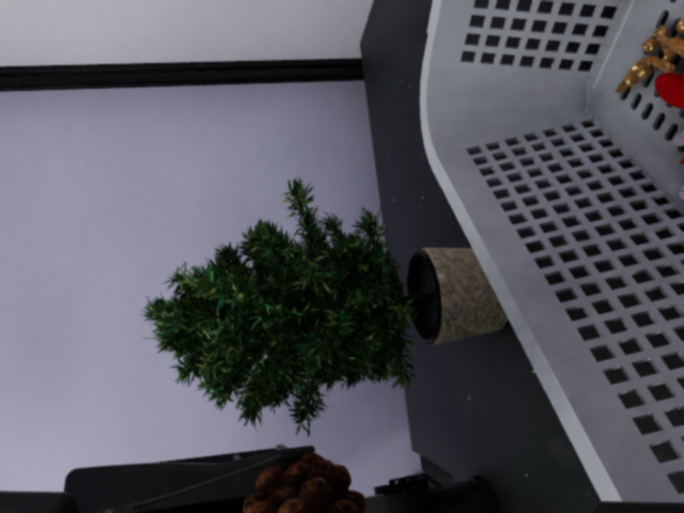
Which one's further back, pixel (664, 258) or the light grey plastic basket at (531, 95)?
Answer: the light grey plastic basket at (531, 95)
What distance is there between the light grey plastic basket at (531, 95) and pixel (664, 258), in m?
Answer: 0.13 m
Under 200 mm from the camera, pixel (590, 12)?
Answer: no
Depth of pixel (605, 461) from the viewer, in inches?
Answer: 7 in
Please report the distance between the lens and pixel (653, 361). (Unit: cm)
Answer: 20 cm
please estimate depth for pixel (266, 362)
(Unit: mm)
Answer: 396 mm
